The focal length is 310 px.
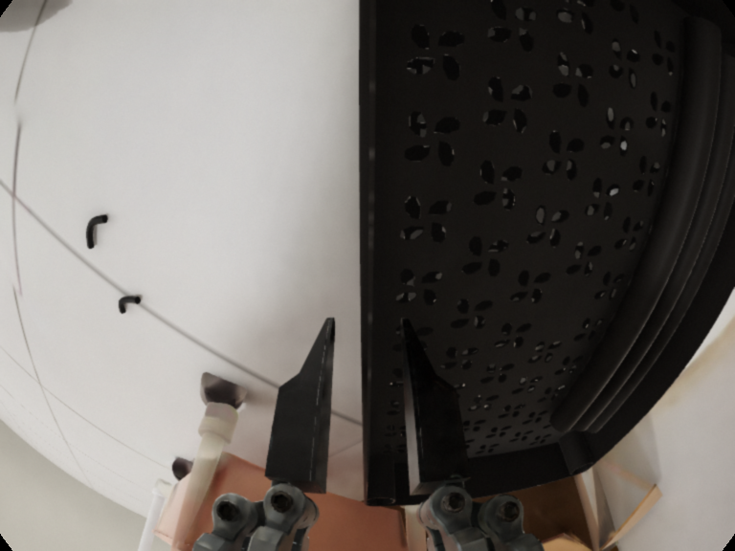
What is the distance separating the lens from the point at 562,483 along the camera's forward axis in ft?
0.68

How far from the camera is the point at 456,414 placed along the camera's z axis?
0.241 feet

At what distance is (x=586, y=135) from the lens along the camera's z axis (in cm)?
8.4

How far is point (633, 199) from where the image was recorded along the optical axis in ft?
0.31

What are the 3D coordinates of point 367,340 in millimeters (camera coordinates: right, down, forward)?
(0, 18, 86)

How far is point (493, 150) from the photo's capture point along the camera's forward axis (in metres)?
0.09

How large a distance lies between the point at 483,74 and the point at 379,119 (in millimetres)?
37

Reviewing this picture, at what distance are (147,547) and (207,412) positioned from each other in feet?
1.12

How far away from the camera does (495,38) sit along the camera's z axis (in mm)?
97

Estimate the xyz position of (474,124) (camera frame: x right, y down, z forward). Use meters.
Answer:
(0.034, -0.048, 0.086)

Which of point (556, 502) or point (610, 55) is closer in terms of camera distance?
point (610, 55)

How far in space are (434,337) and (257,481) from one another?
0.17 m

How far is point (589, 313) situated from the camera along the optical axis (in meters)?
0.13

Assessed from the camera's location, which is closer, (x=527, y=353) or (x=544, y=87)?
(x=544, y=87)

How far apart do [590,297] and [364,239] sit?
4.89 inches

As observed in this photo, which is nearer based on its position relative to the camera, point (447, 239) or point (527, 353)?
point (447, 239)

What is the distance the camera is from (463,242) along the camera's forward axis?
109 mm
